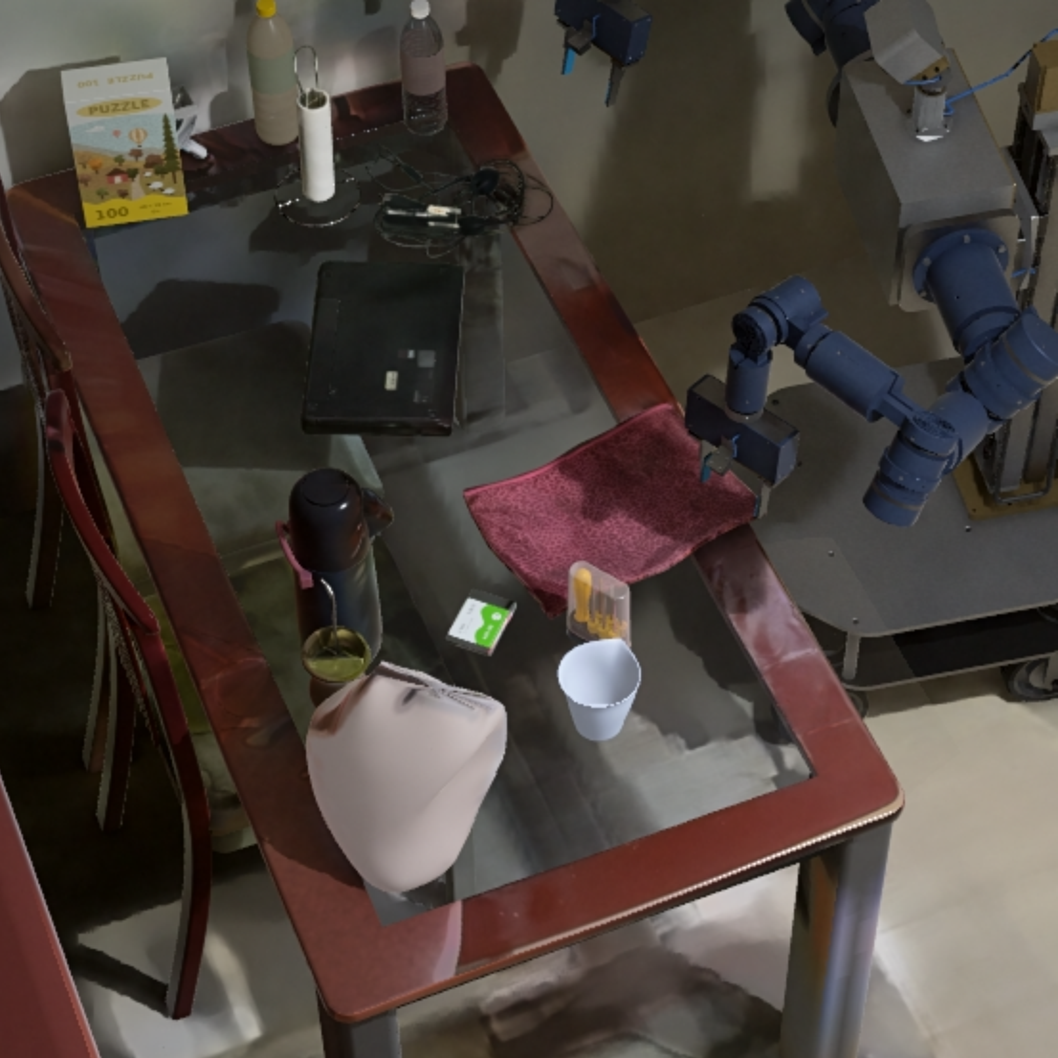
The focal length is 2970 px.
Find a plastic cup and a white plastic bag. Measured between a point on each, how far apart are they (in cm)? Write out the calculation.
Plastic cup: pixel (611, 685), depth ≈ 409.4 cm
White plastic bag: pixel (406, 791), depth ≈ 382.7 cm
Gap across the image ≈ 30.7 cm
Depth gap = 409.4 - 382.7 = 26.7 cm
Distance = √(gap across the image² + depth gap²) = √(30.7² + 26.7²) = 40.7 cm
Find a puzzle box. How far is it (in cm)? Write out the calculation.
Location: (113, 157)
Edges: (72, 150), (177, 135)
Size in the image = √((177 - 72)² + (150 - 135)²) = 106 px
Actual size ≈ 16.3 cm
Distance = focal length × actual size / size in the image = 2970 × 16.3 / 106 = 456.7 cm
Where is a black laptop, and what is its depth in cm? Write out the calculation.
Location: (408, 393)
Edges: (335, 345), (459, 354)
Size in the image = √((459 - 335)² + (354 - 345)²) = 124 px
Actual size ≈ 19.0 cm
Distance = focal length × actual size / size in the image = 2970 × 19.0 / 124 = 455.1 cm
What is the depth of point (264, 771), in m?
4.072
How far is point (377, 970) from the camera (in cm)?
387.2
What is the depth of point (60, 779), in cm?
503.7
